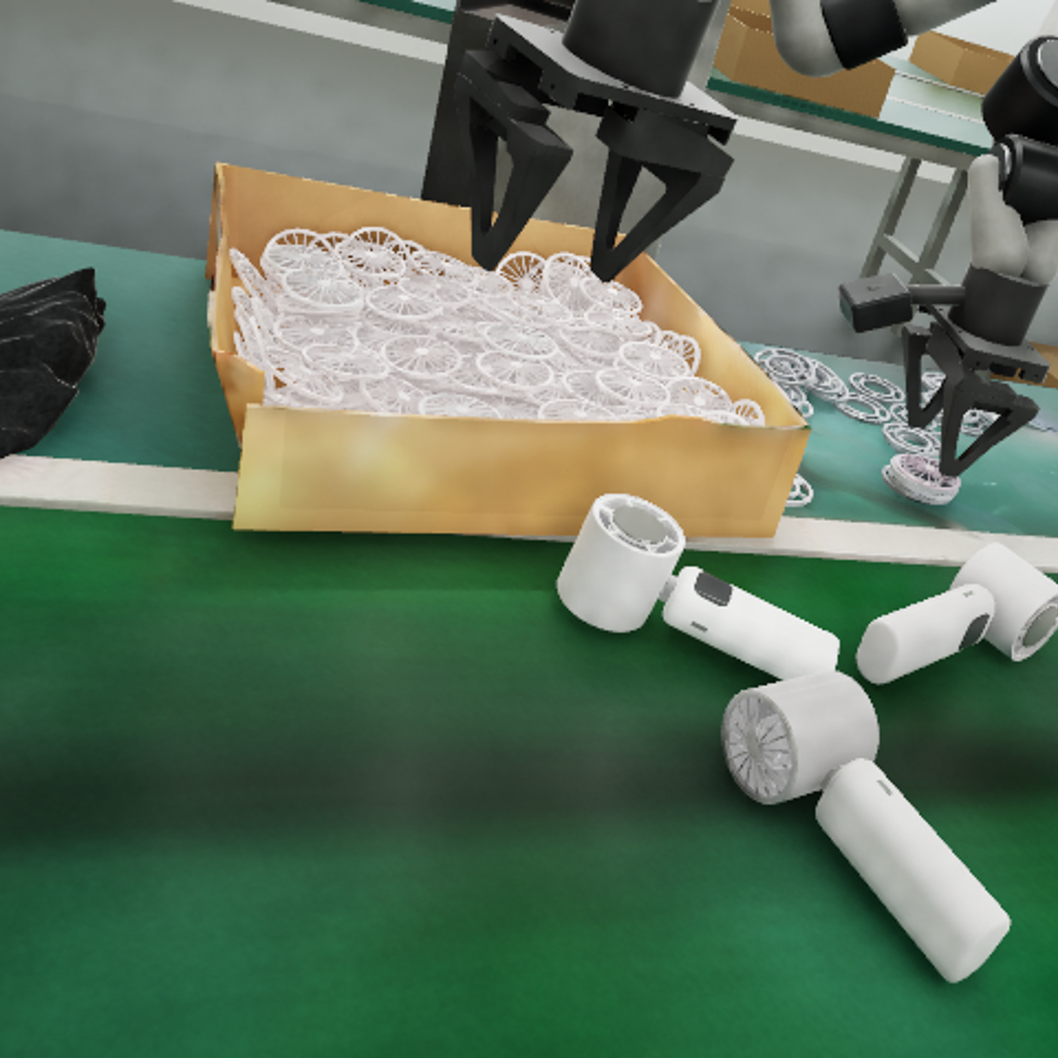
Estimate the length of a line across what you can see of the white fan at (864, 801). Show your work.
True size ≈ 15.0 cm
Opposite edges: (751, 688), (1001, 938)
Apparent size = √((1001 − 751)² + (938 − 688)²) = 354 px
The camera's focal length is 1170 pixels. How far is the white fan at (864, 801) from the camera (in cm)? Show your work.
Distance from the camera = focal length × true size / apparent size = 1170 × 15.0 / 354 = 49.6 cm
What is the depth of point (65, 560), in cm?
55.3
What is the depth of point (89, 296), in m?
0.691
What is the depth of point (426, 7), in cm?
199.5
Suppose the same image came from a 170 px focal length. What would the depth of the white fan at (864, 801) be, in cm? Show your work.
Distance from the camera = focal length × true size / apparent size = 170 × 15.0 / 354 = 7.2 cm
